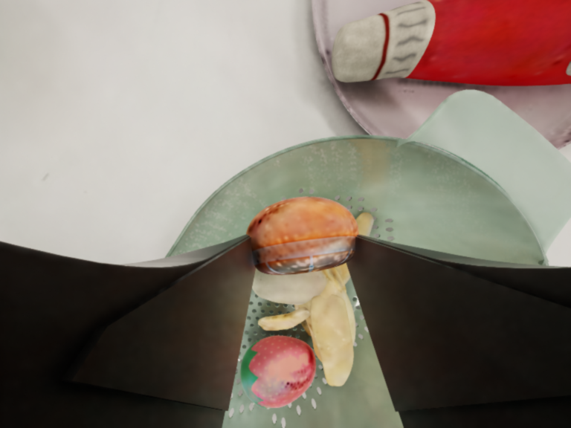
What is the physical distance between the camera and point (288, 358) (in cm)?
15.2

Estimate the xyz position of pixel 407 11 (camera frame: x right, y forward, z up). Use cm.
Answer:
(7.5, 12.1, 12.6)

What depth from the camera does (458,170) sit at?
82mm

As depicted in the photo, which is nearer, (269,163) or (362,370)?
(269,163)

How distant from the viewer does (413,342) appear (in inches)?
2.15

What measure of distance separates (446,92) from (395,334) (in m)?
0.203

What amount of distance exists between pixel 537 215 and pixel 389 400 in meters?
0.148

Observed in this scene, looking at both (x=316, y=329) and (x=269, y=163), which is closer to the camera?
(x=269, y=163)

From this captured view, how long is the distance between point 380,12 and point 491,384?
23.7cm

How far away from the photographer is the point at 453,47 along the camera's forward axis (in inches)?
4.71

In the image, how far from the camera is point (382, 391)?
14.5 centimetres

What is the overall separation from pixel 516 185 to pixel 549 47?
106mm

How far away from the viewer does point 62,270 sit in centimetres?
1.7

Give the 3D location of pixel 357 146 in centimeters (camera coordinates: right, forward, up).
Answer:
(3.2, 8.6, 3.0)

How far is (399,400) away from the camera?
0.063 metres

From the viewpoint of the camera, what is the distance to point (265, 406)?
14.8 centimetres

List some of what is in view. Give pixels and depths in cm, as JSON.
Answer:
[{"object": "red fruit", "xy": [265, 365], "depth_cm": 14.7}]

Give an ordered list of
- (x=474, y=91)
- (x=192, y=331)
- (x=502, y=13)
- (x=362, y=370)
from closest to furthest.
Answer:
1. (x=192, y=331)
2. (x=474, y=91)
3. (x=502, y=13)
4. (x=362, y=370)
